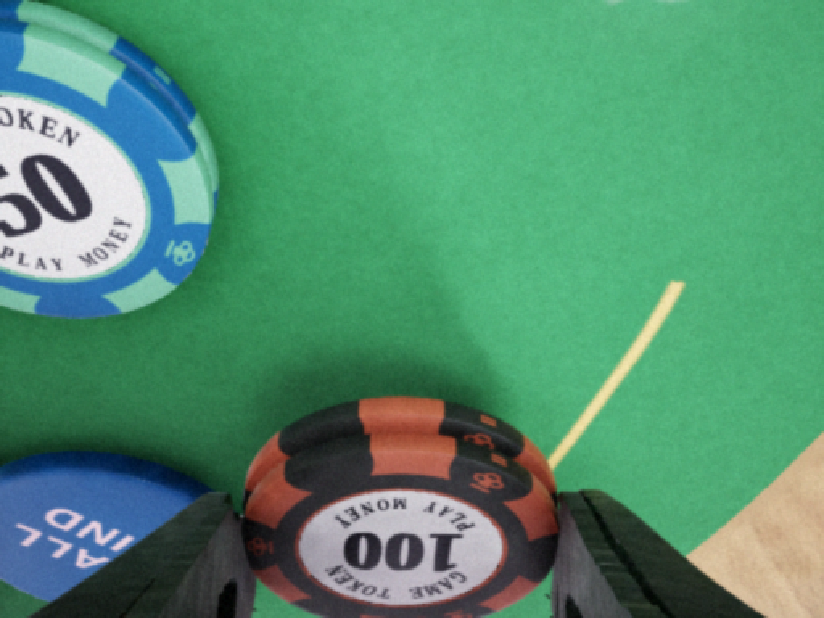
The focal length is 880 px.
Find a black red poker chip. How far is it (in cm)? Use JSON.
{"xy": [411, 527], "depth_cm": 10.6}
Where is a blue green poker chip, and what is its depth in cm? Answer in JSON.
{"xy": [184, 108], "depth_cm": 9.5}
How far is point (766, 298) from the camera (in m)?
0.118
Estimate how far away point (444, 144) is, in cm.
10.1
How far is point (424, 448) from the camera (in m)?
0.097
